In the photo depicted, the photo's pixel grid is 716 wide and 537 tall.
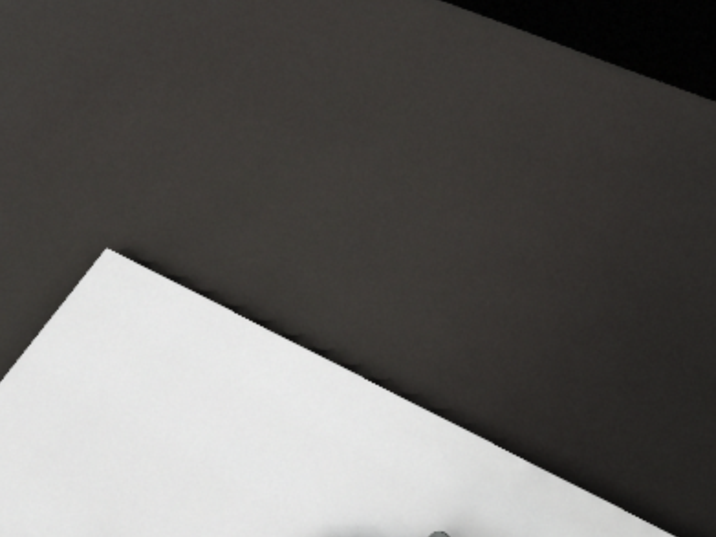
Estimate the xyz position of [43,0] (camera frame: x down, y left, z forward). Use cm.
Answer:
(-12.5, 14.6, 33.4)

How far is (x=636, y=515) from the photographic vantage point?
0.23 m

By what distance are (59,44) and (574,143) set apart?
9.07 inches

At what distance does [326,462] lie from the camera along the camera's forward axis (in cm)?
22.9

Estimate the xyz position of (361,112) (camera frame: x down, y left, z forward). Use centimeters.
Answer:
(-6.6, -0.2, 30.0)

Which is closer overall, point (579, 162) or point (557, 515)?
point (557, 515)

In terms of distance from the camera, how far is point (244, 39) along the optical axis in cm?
32.0

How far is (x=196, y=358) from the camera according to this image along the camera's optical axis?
246mm

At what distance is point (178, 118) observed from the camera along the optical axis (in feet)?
0.99

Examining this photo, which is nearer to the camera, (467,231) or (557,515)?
(557,515)

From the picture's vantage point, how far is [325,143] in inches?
11.55

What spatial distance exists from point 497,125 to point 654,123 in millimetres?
66

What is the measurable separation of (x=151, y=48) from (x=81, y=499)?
19.5 centimetres

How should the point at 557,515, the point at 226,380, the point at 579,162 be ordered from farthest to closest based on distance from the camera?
the point at 579,162 → the point at 226,380 → the point at 557,515

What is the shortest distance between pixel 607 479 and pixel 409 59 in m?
0.19

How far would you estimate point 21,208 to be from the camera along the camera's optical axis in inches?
11.15

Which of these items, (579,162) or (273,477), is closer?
(273,477)

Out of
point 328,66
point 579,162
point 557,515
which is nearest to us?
point 557,515

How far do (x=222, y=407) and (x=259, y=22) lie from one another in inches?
7.11

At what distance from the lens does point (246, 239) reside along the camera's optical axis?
0.27 metres

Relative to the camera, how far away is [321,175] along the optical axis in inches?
11.28

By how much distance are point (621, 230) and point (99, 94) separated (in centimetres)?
22.4

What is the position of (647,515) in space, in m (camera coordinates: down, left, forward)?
(0.079, -0.093, 0.225)
